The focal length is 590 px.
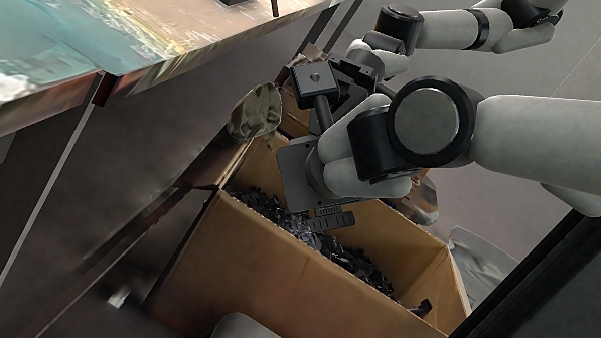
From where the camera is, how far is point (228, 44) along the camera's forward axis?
0.611 metres

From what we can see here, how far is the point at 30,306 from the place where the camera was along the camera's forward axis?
1.121 meters

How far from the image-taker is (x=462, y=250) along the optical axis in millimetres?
2438

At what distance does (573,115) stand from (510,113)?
0.120 ft

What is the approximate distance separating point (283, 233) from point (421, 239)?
1.813 feet

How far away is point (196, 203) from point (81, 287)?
72.0 cm

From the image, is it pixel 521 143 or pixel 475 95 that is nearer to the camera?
pixel 521 143

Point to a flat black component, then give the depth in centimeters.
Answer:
(331,217), 63.8 centimeters

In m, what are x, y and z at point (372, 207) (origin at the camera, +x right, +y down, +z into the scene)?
(0.192, 0.103, 1.560)

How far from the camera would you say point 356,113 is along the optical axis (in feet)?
1.583

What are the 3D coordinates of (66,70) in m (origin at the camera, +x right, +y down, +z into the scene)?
(-0.141, -0.059, 0.350)

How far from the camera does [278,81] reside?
1.570 metres

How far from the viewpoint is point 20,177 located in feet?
1.319

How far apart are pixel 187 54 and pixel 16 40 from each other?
167 millimetres

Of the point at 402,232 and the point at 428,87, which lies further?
the point at 402,232

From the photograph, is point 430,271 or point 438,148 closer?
point 438,148

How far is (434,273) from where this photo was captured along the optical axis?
1535 millimetres

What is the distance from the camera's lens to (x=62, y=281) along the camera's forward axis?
47.83 inches
